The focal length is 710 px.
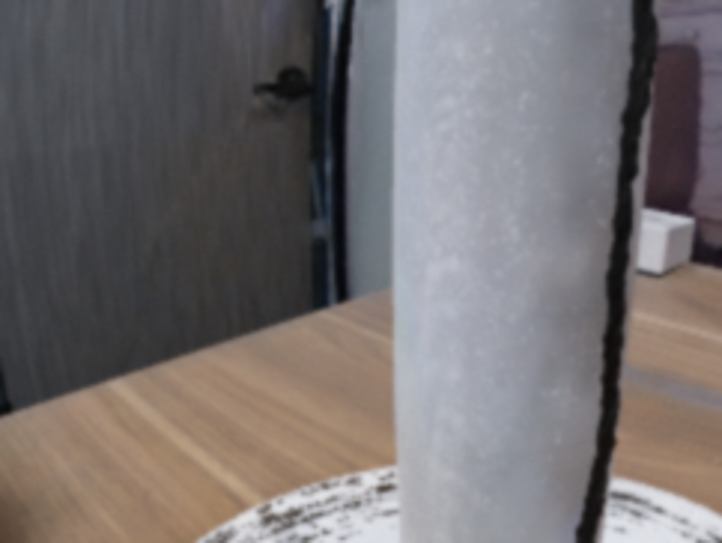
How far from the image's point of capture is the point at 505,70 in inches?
3.90

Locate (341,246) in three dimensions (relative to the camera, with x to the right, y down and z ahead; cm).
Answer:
(-5.6, -7.2, 205.0)

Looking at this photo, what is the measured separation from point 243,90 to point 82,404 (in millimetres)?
1446

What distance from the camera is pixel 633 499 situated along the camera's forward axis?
0.285 metres

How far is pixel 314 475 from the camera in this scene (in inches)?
13.41

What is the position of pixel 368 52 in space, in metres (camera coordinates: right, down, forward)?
(0.007, -0.614, 1.947)

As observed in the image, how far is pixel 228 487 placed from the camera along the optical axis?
13.06 inches

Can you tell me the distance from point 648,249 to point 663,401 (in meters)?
0.251

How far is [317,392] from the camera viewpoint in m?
0.424

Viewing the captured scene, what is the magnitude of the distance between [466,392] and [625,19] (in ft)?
0.215

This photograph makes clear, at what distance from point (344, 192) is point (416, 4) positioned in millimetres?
1951

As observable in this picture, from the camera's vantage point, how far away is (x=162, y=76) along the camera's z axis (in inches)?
62.83

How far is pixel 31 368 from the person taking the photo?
1532 mm

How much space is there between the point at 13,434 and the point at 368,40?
5.713ft

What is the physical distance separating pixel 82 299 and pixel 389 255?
863mm

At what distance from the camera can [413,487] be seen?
5.27 inches

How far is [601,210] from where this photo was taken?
4.17 inches

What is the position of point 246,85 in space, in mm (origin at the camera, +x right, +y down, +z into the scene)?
(-300, -464, 1752)
